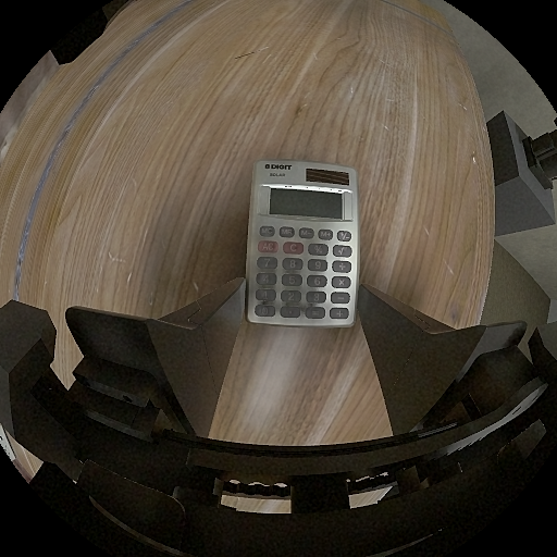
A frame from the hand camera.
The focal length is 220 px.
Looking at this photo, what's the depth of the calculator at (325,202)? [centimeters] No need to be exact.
11
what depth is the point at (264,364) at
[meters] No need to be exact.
0.13
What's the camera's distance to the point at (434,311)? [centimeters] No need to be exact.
13
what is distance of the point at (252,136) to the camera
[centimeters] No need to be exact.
13
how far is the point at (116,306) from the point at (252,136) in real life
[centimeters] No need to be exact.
16
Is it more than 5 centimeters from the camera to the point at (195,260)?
Yes.
